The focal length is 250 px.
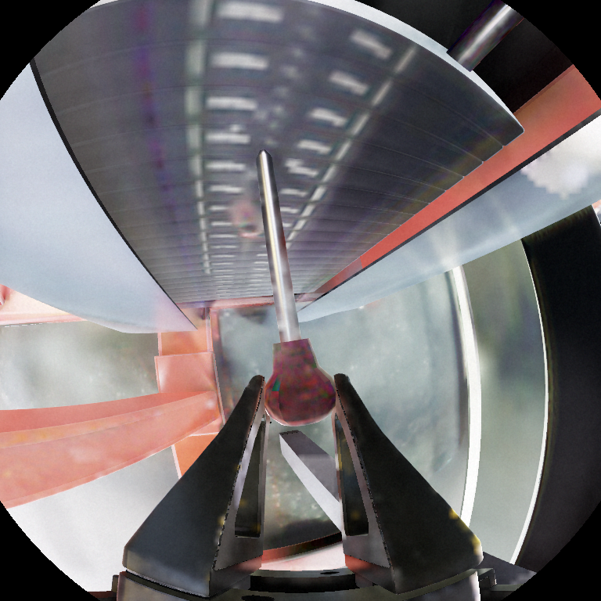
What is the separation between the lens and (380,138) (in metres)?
0.11

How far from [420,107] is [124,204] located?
17.9 centimetres

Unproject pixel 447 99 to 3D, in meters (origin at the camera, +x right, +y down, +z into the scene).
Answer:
(0.072, -0.098, 0.078)

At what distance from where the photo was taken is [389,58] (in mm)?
61

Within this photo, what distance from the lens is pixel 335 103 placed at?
8.7 centimetres

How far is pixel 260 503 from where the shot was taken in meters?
0.07

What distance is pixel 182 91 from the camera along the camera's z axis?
0.07 m

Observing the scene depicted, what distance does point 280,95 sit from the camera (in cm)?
7.9

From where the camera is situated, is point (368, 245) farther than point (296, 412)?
Yes

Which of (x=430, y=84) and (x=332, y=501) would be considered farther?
(x=332, y=501)

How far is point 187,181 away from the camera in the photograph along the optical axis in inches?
4.81

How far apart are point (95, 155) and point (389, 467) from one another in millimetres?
169

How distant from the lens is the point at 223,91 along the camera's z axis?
0.07 m

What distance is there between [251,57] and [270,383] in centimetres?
12.1

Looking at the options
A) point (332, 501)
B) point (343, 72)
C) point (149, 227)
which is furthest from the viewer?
point (332, 501)

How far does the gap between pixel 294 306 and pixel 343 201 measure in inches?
4.57

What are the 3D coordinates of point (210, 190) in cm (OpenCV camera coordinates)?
(-5.6, -6.8, 13.6)

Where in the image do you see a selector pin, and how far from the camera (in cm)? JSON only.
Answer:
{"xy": [296, 379], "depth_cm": 8.0}
